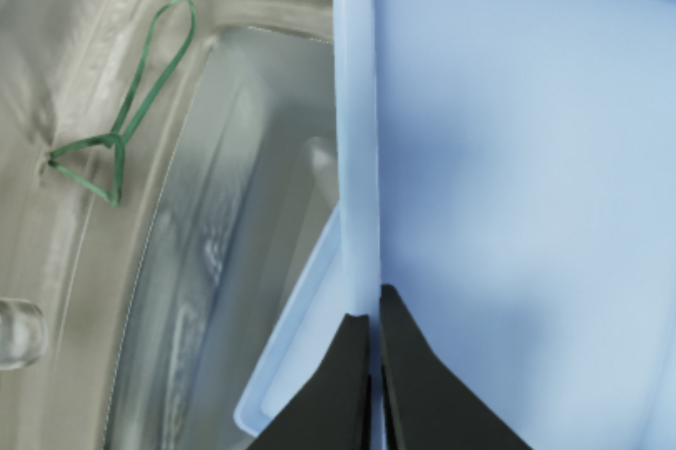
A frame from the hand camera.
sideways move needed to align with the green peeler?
15.6 centimetres left
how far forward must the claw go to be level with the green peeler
16.3 centimetres
